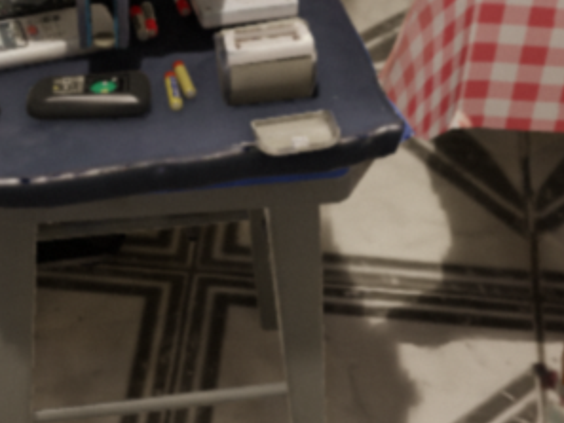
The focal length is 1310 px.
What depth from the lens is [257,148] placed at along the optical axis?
1000 millimetres

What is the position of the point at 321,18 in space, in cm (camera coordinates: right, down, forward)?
(3.5, -16.8, 113.6)

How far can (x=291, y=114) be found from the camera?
103.0 cm

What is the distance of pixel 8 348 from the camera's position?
1184 millimetres

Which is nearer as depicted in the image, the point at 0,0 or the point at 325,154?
the point at 325,154

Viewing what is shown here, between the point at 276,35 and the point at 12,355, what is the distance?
1.306 feet

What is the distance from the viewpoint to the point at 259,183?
1074mm

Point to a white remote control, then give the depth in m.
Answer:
[54,29], 1.091 m

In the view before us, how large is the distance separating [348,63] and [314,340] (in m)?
0.298

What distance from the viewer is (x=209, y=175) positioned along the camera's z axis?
3.308 ft

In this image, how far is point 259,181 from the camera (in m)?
1.073

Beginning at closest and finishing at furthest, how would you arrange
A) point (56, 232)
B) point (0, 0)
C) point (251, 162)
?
point (251, 162), point (0, 0), point (56, 232)

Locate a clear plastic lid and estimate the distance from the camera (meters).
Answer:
(287, 135), 1.005 meters

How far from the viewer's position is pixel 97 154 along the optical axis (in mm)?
995

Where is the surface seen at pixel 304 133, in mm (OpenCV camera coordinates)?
(18, -60, 1006)

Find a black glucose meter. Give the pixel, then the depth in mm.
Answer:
(130, 95), 1019 mm

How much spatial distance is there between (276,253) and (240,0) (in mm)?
226

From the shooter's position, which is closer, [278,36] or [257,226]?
[278,36]

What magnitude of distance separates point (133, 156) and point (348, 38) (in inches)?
9.10

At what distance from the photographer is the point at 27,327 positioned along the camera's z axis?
3.847 feet
